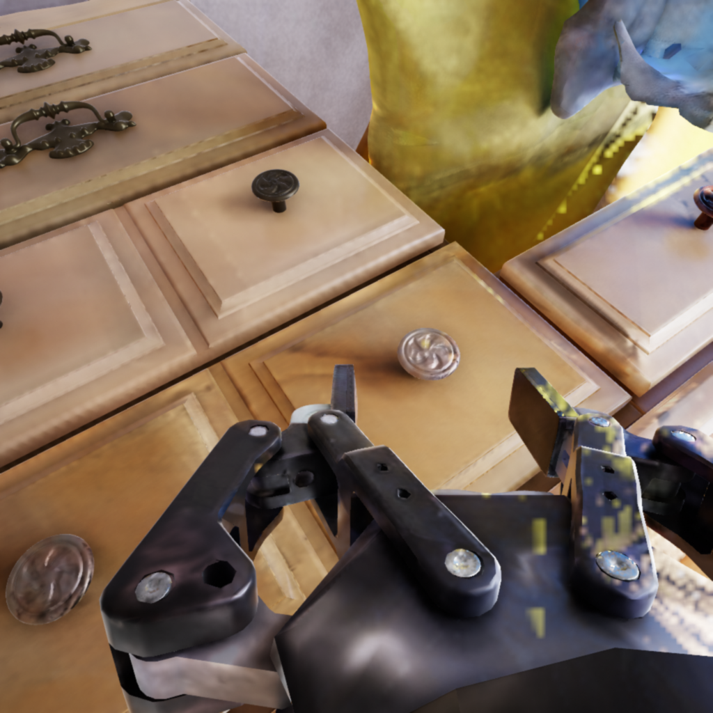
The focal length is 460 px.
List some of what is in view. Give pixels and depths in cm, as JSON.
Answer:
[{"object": "drawer", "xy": [142, 269], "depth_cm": 29.5}]

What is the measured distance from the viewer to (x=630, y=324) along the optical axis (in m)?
0.258

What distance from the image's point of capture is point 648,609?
0.072 metres

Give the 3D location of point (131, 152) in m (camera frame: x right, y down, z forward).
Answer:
(-0.170, -0.155, 0.348)

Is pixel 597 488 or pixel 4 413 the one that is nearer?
pixel 597 488

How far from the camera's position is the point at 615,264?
0.923 feet

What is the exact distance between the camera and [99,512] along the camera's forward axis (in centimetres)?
20.6

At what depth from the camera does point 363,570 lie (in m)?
0.081

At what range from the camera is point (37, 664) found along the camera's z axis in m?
0.175

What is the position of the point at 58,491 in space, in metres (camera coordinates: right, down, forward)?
(-0.137, 0.062, 0.211)

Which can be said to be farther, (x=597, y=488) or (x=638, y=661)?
(x=597, y=488)

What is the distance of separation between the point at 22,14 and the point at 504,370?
2.121ft

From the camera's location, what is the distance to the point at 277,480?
0.394ft

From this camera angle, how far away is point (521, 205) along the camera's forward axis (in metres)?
0.475

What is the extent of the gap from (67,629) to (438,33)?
371 mm

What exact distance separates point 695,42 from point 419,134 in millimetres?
186

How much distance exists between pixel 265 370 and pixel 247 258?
0.083m
